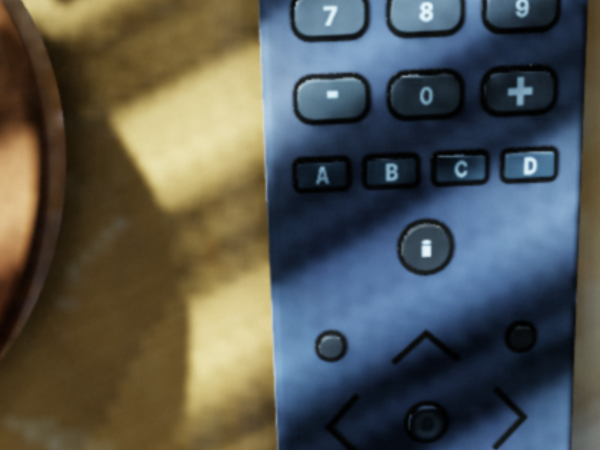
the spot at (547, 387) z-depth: 7 inches
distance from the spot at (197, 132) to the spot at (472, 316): 2 inches
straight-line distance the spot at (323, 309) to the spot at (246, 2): 2 inches
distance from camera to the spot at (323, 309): 7 inches
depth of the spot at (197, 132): 8 inches
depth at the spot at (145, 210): 8 inches
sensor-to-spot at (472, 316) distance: 7 inches
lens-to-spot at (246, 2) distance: 8 inches
